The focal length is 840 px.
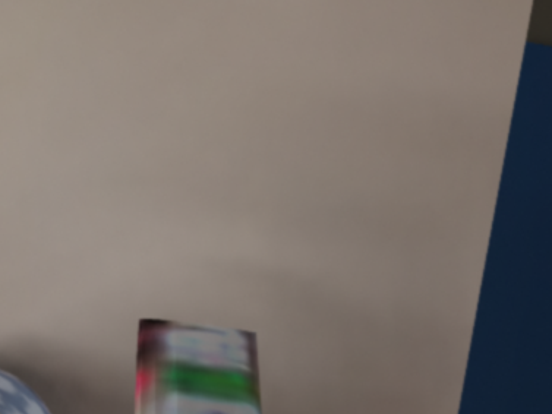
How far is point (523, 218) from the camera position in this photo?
102.8 centimetres

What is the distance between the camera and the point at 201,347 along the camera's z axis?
16.2 centimetres

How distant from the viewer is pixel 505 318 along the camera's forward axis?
1.019 m

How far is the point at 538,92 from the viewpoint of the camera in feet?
3.405

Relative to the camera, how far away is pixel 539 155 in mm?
1034

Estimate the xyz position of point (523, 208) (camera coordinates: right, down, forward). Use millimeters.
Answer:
(289, 3, 1029)

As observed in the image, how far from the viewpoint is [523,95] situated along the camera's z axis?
3.398ft

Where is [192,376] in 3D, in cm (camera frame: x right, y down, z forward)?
(-1.5, 3.0, 14.8)

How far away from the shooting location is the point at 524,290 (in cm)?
102.4

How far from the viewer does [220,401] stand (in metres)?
0.140

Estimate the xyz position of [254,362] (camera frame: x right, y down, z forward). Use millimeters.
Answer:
(-4, 30, 163)

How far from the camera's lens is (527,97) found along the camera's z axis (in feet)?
3.400
